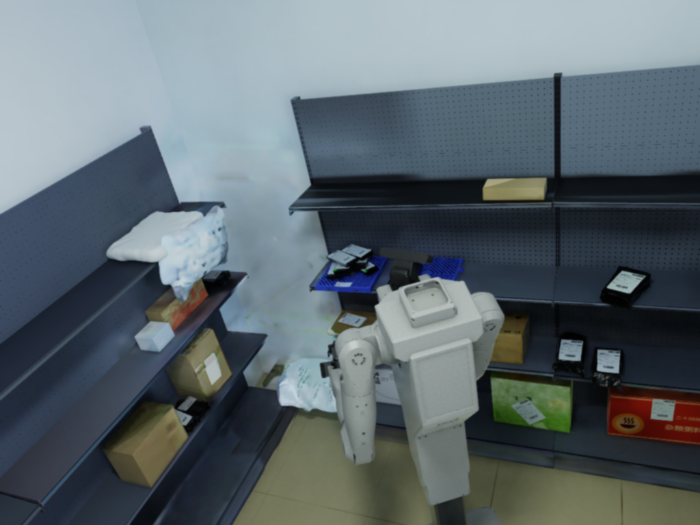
### So how far away from us is the tan box seen at [531, 191] in this picture? Tell me briefly.
2.32 m, roughly.

### What's the depth of the white sack seen at [163, 240] in this frame? Tell me briefly.
2.52 m from the camera.

### camera to the point at [66, 361] distance pls
Answer in a sentence.
The depth is 2.48 m.

### need distance the point at [579, 441] to the white sack seen at [163, 240]
Tell me briefly.
Roughly 2.28 m.

### Looking at this photo, what's the depth of the carton seen at [155, 431]? Answer in a sentence.
I'd estimate 2.62 m.

### The point at [10, 396] nearer to the lens than the point at [353, 338]?
nope

